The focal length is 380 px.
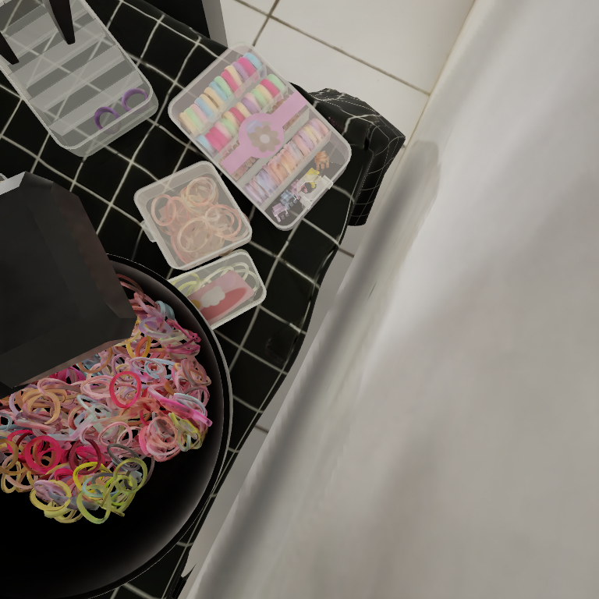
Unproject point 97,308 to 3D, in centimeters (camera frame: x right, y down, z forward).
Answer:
(-6.3, 0.3, 11.8)

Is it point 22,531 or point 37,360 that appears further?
point 22,531

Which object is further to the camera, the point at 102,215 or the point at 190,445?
the point at 102,215

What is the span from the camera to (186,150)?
0.954 ft

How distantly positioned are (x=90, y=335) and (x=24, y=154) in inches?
9.90

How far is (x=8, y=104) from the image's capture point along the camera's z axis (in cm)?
29.1

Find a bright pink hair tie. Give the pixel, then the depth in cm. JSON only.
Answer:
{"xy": [40, 437], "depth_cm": 22.8}

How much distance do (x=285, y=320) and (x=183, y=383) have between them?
0.08 m

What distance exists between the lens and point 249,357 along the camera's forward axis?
0.28m

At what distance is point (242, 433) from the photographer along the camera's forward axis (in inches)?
10.97

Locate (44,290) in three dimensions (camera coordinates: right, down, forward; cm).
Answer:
(-7.6, -0.3, 11.4)

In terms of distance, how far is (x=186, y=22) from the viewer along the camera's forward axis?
1.504ft

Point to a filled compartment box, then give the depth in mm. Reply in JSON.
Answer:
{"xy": [293, 177], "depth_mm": 268}

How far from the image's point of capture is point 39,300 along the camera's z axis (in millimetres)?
114

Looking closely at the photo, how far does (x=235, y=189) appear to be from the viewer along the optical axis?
289 millimetres

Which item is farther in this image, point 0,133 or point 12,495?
point 0,133

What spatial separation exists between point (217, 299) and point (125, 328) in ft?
0.43

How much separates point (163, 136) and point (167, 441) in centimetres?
22.2

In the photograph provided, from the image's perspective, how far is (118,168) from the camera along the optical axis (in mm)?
285
